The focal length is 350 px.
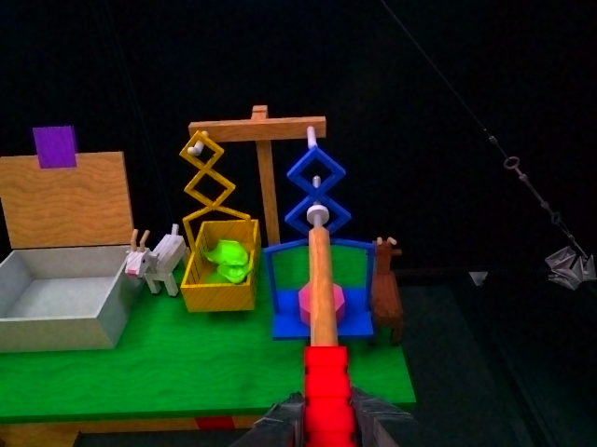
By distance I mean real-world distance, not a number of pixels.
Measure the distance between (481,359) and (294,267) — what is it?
278 mm

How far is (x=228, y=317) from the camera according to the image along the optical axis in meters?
0.33

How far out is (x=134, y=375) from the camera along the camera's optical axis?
11.29 inches

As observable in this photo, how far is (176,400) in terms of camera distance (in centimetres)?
26.9

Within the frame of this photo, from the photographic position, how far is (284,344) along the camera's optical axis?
30.5 cm

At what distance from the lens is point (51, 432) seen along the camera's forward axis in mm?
392

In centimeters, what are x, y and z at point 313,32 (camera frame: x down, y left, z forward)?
(-19.5, -1.6, 36.1)

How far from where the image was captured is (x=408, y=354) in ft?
1.51

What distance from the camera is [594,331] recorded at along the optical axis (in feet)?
1.56

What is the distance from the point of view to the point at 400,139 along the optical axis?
433mm

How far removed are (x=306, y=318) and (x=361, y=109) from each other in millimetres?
257

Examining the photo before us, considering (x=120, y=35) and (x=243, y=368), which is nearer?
(x=243, y=368)

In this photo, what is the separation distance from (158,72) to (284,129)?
7.67 inches

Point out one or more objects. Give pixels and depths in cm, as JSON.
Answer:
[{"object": "rod", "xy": [325, 379], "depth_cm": 12.7}, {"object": "white goat", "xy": [167, 250], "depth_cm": 33.9}, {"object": "toy corn leaf", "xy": [240, 254], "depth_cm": 34.7}, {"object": "basket", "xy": [239, 292], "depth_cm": 29.9}]

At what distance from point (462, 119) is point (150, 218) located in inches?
16.70

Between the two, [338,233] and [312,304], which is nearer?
[312,304]

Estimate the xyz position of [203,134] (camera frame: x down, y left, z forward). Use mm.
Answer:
(-66, 71, 264)

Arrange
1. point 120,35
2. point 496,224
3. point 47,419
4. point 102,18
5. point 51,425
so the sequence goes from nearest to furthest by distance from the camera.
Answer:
point 47,419, point 102,18, point 120,35, point 51,425, point 496,224
